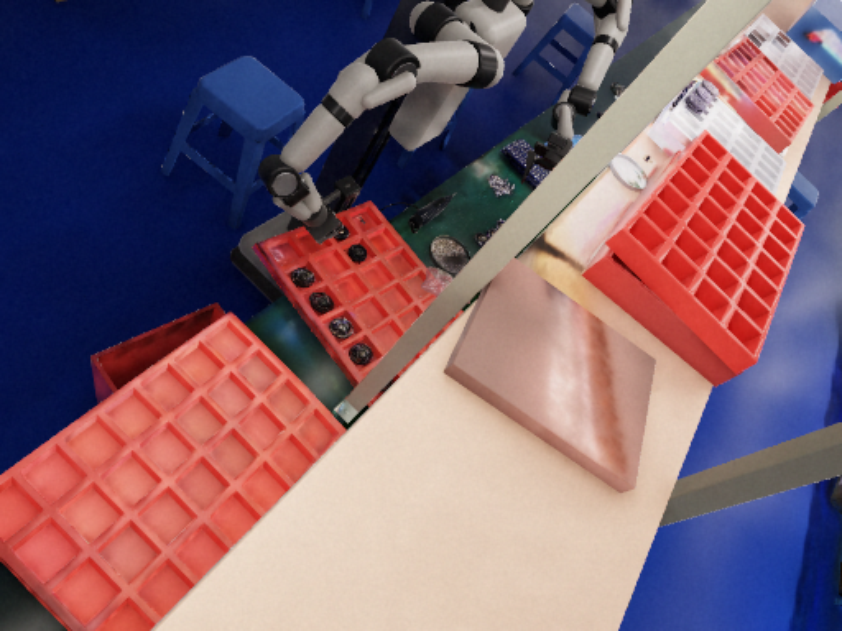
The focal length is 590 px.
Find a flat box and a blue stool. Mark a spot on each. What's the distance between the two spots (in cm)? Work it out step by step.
Flat box: at (518, 314), depth ≈ 84.8 cm
Blue stool: at (255, 105), depth ≈ 194.2 cm
Difference in the image plane ≈ 96.7 cm
Depth difference = 194.2 - 84.8 = 109.4 cm
Distance = √(difference in the image plane² + depth difference²) = √(96.7² + 109.4²) = 146.0 cm
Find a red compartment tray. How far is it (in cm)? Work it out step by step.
Pixel: (703, 260)
Opposite edges: (654, 184), (776, 305)
Apparent size = √((776 - 654)² + (305 - 184)²) = 172 px
True size ≈ 30.7 cm
Depth = focal length × true size / apparent size = 590 × 30.7 / 172 = 105.3 cm
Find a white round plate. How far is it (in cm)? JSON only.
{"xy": [633, 178], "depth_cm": 124.6}
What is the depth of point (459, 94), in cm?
152.5
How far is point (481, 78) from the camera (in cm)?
119.6
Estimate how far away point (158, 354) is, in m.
1.694
